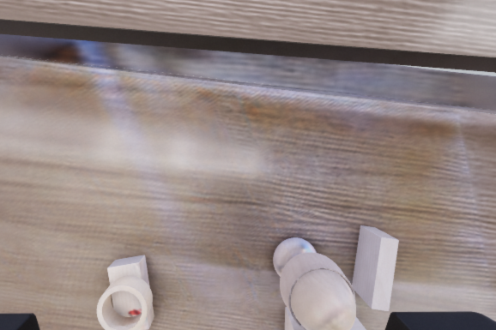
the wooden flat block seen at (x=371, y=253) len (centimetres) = 6
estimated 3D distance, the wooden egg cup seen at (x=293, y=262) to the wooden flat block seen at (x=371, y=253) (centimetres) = 8
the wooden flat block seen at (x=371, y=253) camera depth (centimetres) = 20
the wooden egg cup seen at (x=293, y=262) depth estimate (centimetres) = 17
